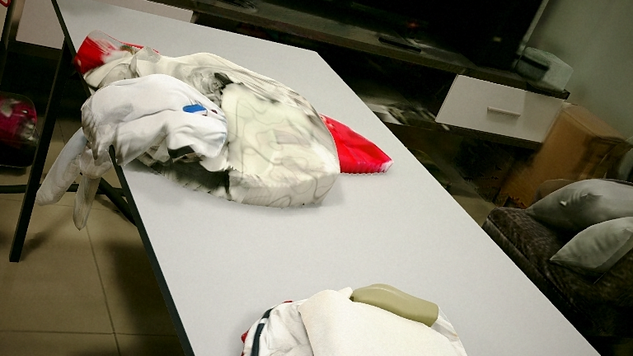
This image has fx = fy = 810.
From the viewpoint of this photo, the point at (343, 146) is one hundred sixty-three centimetres away.
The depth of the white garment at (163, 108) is one hundred twenty-eight centimetres.
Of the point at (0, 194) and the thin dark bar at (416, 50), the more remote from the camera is the thin dark bar at (416, 50).
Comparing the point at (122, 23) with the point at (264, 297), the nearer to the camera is the point at (264, 297).
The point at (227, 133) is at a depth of one hundred thirty-five centimetres.
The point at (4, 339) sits one hundred ninety-four centimetres from the camera.
